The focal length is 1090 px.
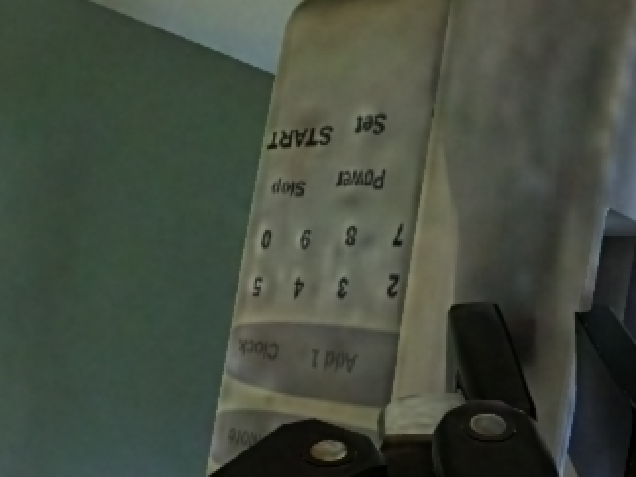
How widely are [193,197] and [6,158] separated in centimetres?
8.1

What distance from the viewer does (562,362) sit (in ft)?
0.528

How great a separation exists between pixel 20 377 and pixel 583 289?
275 millimetres

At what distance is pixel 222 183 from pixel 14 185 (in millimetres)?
91

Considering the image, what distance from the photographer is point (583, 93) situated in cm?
16.8

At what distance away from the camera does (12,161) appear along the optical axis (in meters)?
0.389

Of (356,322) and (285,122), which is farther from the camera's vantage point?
(285,122)

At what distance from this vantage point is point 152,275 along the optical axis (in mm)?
426

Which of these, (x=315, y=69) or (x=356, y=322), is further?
(x=315, y=69)

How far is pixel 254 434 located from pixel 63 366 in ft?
0.495

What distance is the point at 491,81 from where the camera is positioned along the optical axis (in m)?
0.189

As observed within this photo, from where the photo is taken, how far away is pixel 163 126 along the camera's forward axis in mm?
431

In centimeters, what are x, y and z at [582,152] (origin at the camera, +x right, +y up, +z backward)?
(4.0, 1.3, -16.6)

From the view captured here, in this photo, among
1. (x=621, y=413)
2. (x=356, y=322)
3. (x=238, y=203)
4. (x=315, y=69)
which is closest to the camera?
(x=621, y=413)

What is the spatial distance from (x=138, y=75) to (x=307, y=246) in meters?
0.177

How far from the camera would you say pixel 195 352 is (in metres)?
0.439

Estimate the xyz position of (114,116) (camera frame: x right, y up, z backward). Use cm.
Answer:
(-7.8, 4.7, -41.6)

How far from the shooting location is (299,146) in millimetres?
283

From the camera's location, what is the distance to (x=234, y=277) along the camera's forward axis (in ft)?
1.483

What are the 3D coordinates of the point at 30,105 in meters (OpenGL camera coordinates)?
(-0.105, 0.049, -0.394)

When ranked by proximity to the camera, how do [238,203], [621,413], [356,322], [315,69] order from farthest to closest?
[238,203] > [315,69] > [356,322] > [621,413]

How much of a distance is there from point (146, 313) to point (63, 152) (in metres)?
0.070

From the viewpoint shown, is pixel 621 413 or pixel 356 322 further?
pixel 356 322
